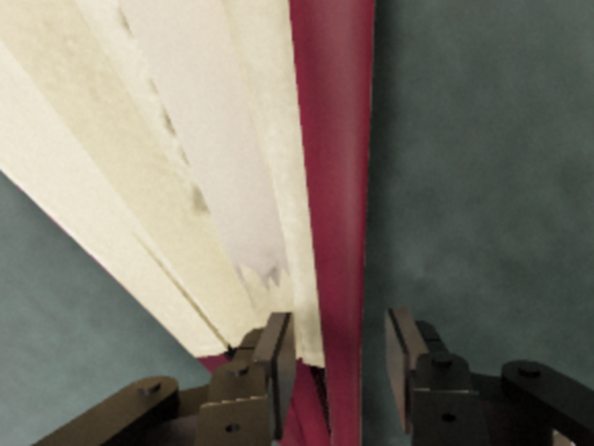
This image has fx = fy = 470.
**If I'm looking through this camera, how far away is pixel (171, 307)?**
197 mm.

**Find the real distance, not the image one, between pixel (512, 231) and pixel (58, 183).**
166 mm.

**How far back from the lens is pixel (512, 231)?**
161 mm.

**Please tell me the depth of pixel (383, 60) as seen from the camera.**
149 mm.

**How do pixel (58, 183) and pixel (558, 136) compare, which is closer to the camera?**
Pixel (558, 136).

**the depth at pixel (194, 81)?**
135 mm.

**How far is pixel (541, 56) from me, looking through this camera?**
137 mm.

